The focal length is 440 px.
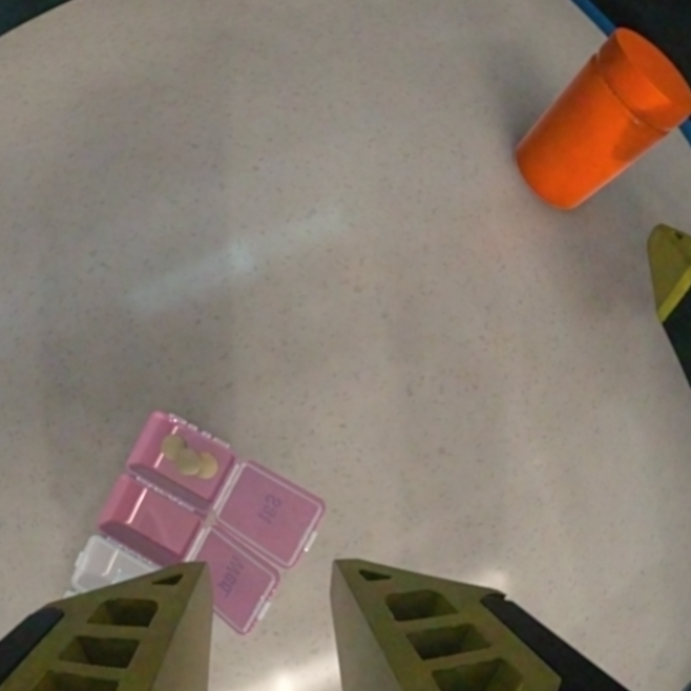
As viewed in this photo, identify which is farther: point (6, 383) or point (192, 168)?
point (192, 168)

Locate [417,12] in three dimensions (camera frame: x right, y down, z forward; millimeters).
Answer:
(66, -254, 265)

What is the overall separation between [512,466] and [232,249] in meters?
0.171

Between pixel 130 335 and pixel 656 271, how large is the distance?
237 millimetres

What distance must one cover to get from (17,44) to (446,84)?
0.310 m

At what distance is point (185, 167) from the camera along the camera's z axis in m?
0.202

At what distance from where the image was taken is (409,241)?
214 millimetres

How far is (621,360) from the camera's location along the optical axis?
0.745ft

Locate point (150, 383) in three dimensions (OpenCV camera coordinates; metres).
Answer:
(-0.085, 0.016, 0.177)

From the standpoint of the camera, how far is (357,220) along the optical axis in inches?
8.33

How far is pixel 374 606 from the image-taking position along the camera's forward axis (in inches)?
2.38

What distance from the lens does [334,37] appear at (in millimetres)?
242

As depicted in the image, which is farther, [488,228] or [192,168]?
[488,228]

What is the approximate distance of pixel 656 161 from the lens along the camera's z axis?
281 mm

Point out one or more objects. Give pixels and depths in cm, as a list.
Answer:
- orange container [561, 148]: 20.0 cm

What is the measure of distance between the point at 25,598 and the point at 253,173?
0.243 meters

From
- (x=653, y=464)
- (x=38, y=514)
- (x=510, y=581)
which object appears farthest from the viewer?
(x=653, y=464)

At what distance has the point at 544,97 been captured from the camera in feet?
0.870
